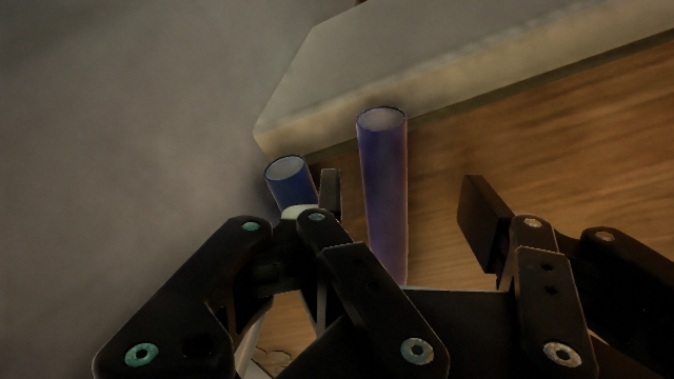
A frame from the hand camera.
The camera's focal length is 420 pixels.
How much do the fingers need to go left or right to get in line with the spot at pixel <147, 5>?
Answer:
left by 94mm
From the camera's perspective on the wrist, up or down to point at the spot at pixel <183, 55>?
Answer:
up
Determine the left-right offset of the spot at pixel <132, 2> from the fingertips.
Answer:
left by 97mm
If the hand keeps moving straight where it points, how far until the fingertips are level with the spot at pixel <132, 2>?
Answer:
8mm
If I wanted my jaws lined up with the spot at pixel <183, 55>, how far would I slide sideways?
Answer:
left by 84mm
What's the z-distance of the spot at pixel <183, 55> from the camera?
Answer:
166mm
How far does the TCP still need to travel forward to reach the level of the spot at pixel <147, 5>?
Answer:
15mm
